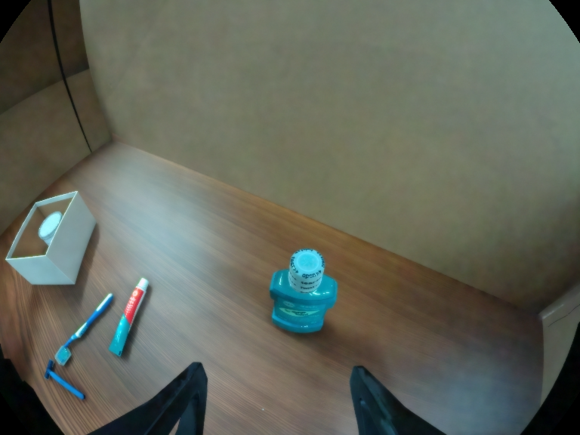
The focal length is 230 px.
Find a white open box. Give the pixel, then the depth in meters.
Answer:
(54, 262), 0.276 meters

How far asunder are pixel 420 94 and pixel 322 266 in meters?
0.243

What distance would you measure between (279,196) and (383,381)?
1.301 ft

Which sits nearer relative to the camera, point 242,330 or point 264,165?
point 242,330

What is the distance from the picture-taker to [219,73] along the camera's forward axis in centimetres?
35.5

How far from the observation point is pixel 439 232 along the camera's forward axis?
1.127 feet

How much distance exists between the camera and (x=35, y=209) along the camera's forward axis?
0.341m

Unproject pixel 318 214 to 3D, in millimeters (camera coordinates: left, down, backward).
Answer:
(-57, -5, -467)

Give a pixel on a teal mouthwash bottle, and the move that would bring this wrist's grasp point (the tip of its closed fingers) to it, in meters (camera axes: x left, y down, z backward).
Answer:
[299,313], offset (-0.017, 0.039, -0.171)

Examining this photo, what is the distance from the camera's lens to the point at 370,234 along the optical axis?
1.409 feet

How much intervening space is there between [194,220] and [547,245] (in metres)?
0.694

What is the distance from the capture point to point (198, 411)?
0.236 ft

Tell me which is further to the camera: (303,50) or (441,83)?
(303,50)

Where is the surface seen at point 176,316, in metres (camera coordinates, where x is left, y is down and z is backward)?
(0.183, 0.160, -0.322)

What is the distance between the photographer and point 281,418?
9.02 inches

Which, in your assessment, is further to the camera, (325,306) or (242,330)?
(242,330)

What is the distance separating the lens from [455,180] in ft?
0.910

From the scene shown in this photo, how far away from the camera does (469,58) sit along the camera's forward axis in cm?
16.9

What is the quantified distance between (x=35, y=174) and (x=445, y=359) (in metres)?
1.278
